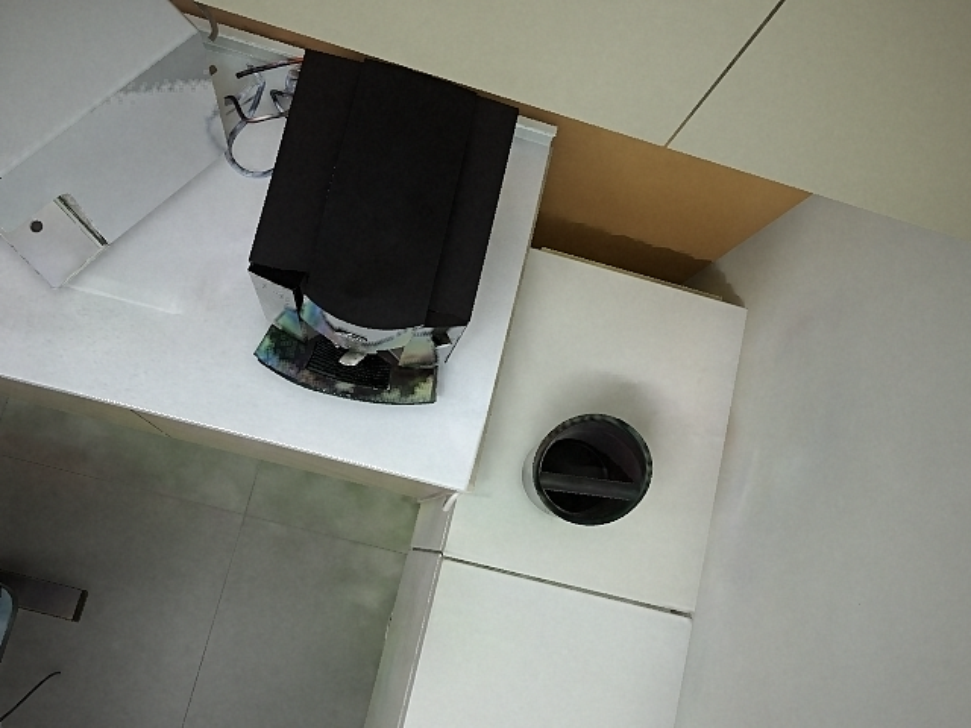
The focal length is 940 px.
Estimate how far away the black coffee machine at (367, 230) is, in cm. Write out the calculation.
Physical size ~ 28.4 cm
Edges: (264, 205), (483, 260)
Apparent size = sqrt((483 - 264)**2 + (260 - 205)**2) = 226 px
Distance from the camera = focal length * physical size / apparent size = 940 * 28.4 / 226 = 118.1 cm
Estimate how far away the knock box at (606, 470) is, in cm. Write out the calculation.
Physical size ~ 19.1 cm
Edges: (532, 470), (652, 470)
Apparent size = 652 - 532 = 120 px
Distance from the camera = focal length * physical size / apparent size = 940 * 19.1 / 120 = 149.6 cm
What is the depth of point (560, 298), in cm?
167.9
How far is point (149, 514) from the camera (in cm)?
217.6
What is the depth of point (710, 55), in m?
0.72
